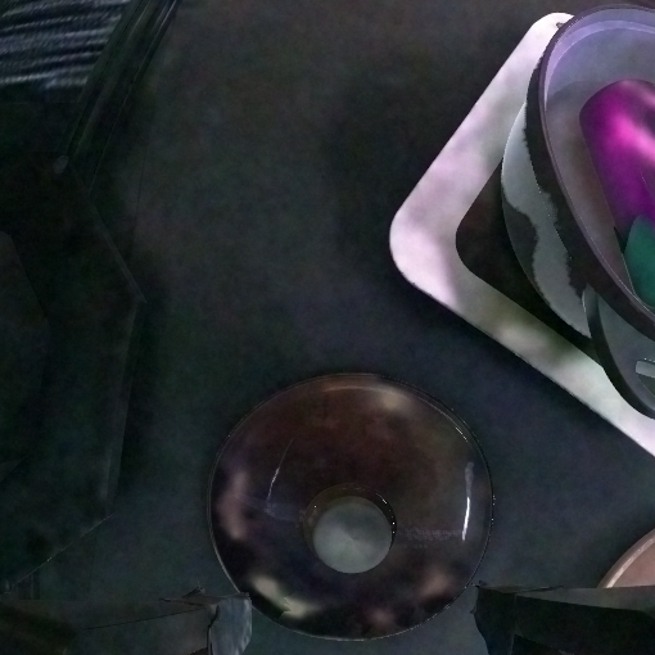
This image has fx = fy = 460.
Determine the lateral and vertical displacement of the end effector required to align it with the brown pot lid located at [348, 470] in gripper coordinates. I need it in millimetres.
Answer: 5 left / 28 up
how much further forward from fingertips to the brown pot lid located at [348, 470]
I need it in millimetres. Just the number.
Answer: 49
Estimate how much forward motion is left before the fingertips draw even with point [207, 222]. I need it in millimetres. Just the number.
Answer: 63
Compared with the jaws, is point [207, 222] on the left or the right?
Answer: left
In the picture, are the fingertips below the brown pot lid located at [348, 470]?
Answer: yes
